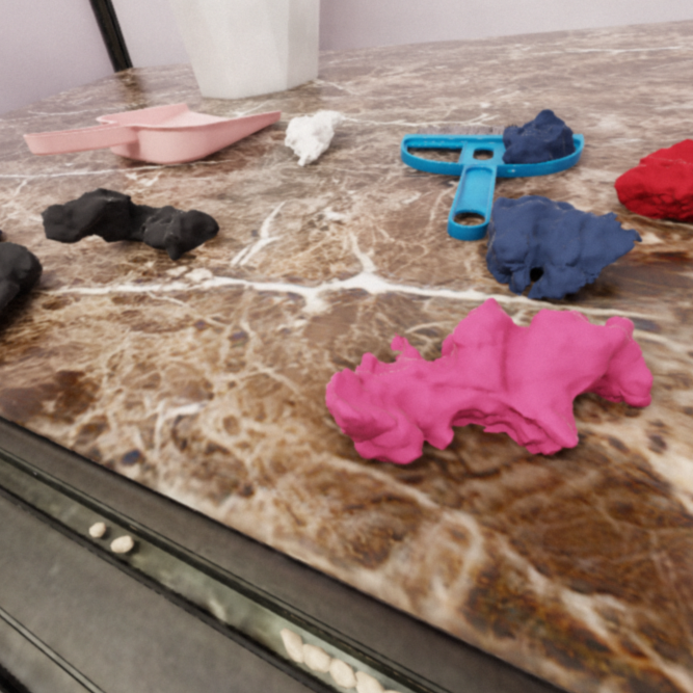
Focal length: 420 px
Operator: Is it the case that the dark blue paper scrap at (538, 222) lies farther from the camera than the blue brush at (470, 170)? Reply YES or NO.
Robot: NO
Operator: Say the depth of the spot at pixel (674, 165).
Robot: 19.8 cm
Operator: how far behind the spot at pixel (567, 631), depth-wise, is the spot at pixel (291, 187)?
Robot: 16.1 cm
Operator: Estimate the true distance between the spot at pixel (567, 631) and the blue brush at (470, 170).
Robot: 22.1 cm
